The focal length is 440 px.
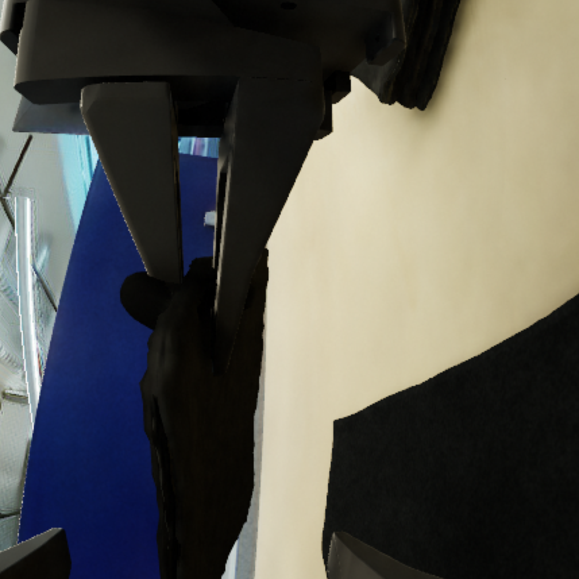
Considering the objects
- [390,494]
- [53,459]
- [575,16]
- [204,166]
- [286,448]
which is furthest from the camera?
[204,166]

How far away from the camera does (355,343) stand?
16.17 inches

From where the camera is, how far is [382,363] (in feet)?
1.154

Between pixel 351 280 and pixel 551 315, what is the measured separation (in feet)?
0.871

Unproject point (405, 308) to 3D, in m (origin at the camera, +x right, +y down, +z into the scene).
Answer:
(0.088, 0.015, 0.326)

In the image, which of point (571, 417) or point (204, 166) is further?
point (204, 166)

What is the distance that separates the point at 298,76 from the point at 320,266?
0.455 meters

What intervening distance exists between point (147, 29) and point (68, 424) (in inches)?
28.96

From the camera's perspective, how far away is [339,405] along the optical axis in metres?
0.427

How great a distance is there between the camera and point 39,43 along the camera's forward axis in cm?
7.4

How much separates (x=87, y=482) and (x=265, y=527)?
30.1cm

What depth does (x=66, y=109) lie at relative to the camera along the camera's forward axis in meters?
1.400

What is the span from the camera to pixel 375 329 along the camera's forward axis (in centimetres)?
37.2

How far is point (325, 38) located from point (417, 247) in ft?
0.744

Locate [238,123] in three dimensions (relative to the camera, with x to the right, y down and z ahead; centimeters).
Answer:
(-1.0, -3.5, 8.8)

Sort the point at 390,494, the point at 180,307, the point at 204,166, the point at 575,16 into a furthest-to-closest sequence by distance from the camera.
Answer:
the point at 204,166
the point at 390,494
the point at 575,16
the point at 180,307

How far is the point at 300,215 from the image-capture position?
0.660 meters

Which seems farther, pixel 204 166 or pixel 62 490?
pixel 204 166

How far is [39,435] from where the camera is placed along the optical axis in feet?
2.089

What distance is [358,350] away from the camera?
0.403 m

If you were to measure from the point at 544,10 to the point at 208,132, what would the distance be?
7.63 inches

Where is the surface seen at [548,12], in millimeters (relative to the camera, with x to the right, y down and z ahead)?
(144, -136, 172)

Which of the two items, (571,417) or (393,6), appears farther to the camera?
(571,417)
